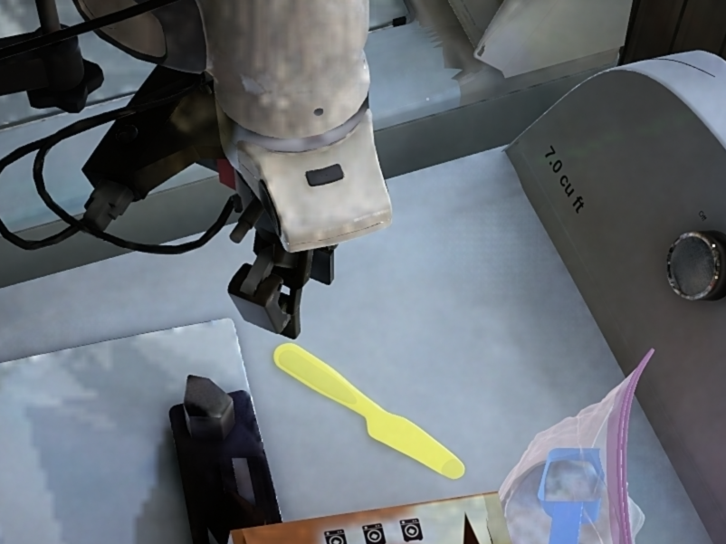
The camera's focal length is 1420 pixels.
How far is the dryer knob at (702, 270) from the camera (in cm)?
98.8
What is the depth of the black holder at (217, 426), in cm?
101.2
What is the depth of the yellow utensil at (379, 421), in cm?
107.8
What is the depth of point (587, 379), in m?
1.07
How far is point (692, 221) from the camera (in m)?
1.01
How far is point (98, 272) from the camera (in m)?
1.11
